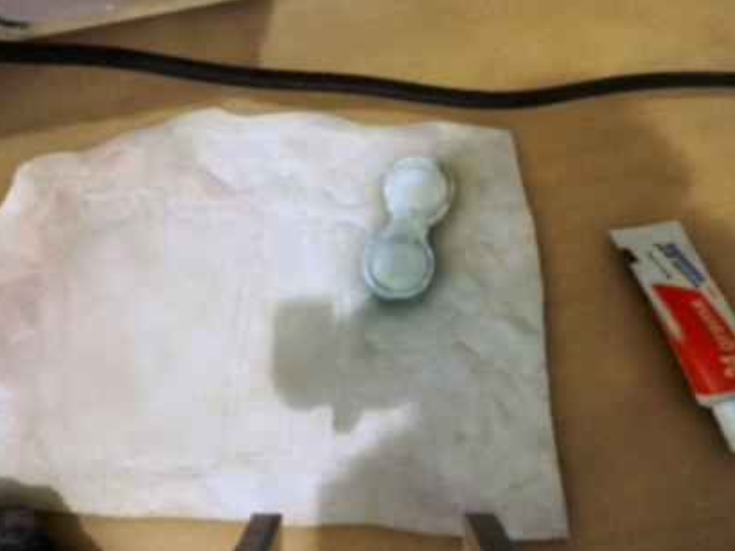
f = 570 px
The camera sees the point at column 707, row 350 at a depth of 22 cm.
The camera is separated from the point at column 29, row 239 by 25 cm.
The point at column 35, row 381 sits 24 cm from the camera.
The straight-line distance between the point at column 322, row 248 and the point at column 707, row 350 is 16 cm.
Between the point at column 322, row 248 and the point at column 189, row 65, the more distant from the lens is the point at column 322, row 248.
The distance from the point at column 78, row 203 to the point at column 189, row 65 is 11 cm.
